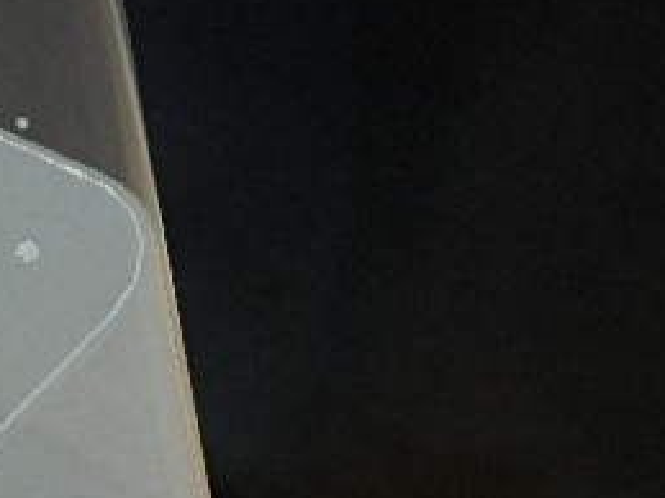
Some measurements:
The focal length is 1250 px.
Q1. I need to know: is the spot at (x=530, y=378) nearer the camera than the spot at (x=358, y=450) is?
A1. yep

Q2. Could you tell me how far apart the spot at (x=561, y=78) and the spot at (x=358, y=450) really are?
A2. 0.078 metres

Q3. What is the distance between the camera and the spot at (x=258, y=358)?
A3. 0.176 metres

Q4. what's the gap in depth from the spot at (x=607, y=32) to the spot at (x=296, y=93)
A4. 0.027 metres

Q5. Give me the range from the camera to the spot at (x=561, y=78).
A5. 0.115 metres

Q6. Is the gap between the camera and the spot at (x=458, y=155) smaller than 0.067 metres?
A6. nope

